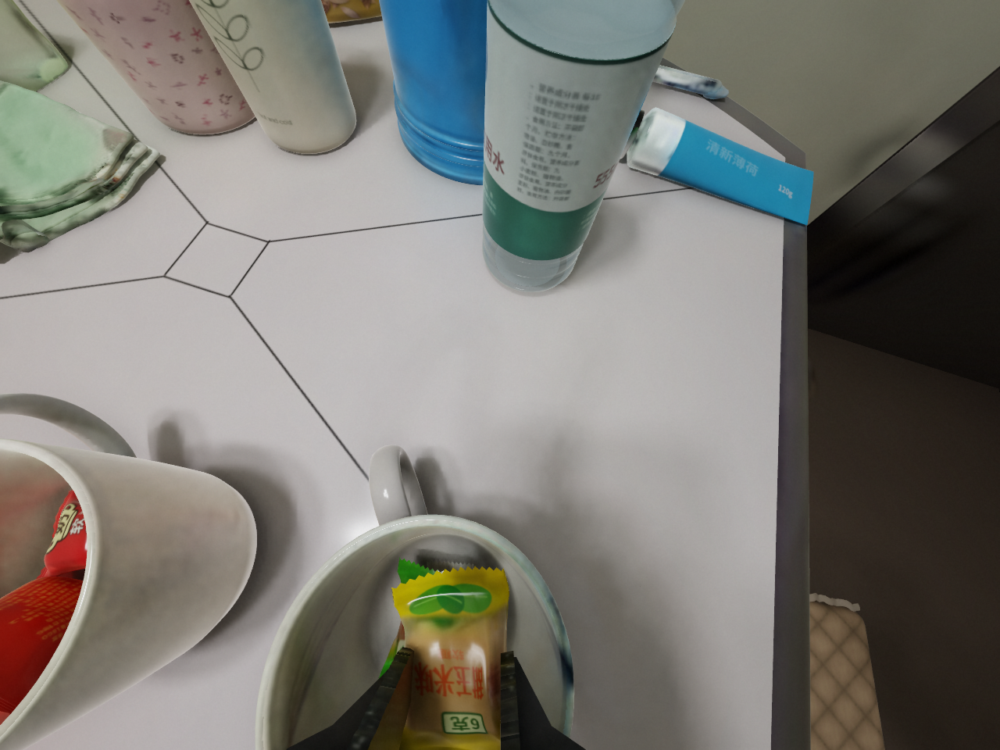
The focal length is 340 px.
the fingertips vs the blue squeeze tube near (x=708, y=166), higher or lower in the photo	lower
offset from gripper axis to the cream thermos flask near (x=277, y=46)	left 0.109 m, then up 0.261 m
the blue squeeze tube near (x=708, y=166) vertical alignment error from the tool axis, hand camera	up 0.238 m
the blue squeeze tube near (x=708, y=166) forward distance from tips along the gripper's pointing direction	0.124 m
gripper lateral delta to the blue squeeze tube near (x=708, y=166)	right 0.156 m
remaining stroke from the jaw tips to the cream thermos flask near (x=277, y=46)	0.065 m
